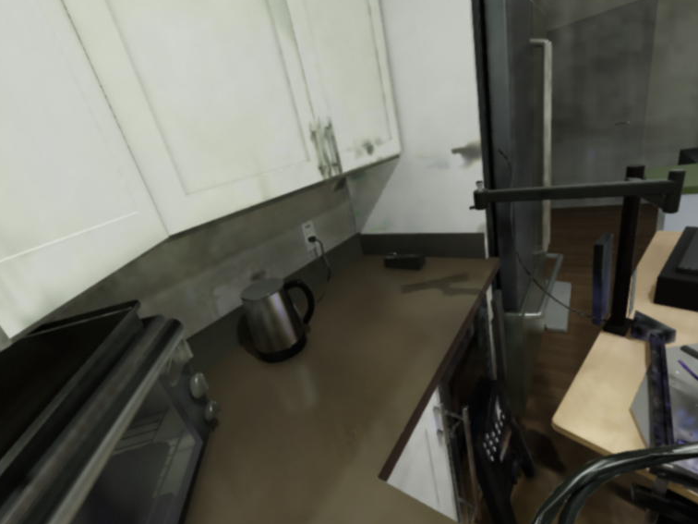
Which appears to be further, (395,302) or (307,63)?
(395,302)

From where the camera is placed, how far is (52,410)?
1.166ft

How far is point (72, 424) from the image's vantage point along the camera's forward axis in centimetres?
37.8

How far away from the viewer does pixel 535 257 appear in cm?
156.8

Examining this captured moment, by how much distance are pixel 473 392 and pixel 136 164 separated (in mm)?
1159

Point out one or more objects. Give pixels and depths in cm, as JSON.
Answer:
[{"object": "dark rectangular block", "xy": [397, 263], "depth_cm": 127.5}, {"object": "electric kettle", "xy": [282, 330], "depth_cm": 85.2}]

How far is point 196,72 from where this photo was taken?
1.922 ft

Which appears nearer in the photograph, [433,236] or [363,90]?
[363,90]

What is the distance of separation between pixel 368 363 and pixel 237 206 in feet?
1.62

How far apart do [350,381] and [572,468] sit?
47.94 inches

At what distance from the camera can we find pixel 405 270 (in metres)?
1.26

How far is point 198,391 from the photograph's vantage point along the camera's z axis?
24.80 inches

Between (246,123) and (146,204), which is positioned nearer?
(146,204)

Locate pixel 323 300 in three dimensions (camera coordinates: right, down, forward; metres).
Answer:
(-0.097, 0.149, 1.171)

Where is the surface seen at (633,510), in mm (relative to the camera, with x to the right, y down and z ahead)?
(1033, 901, 1115)

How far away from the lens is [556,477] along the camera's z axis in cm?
126.6

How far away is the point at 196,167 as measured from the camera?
594 millimetres

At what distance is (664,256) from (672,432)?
0.88m
